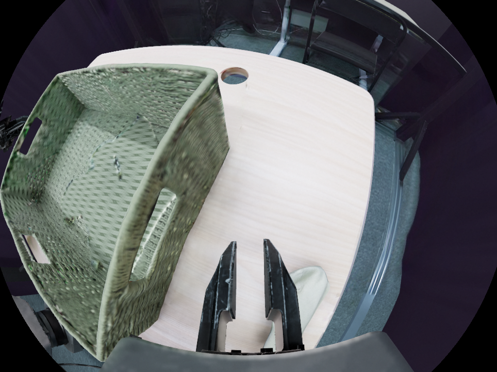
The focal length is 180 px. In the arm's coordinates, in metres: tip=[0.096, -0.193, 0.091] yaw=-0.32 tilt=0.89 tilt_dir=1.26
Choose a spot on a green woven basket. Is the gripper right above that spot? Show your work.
Green woven basket: pixel (94, 186)
Spot straight below the gripper: (250, 237)
Gap right in the image ≈ -0.247 m
Gap up in the image ≈ 0.061 m
Image right, in the arm's axes = (cos(yaw), sin(yaw)) = (cos(-0.32), sin(-0.32)) = (0.949, -0.315)
Image up, in the arm's axes = (-sin(yaw), cos(yaw)) = (0.315, 0.949)
Move = gap right × image right + gap up × image up = -0.247 × (0.949, -0.315) + 0.061 × (0.315, 0.949) = (-0.215, 0.136) m
Goal = tip + move = (0.096, -0.193) + (-0.215, 0.136) = (-0.119, -0.057) m
Distance to move = √((-0.215)² + 0.136²) = 0.254 m
Lined up (within 0.02 m)? 0.254 ≥ 0.02, so no
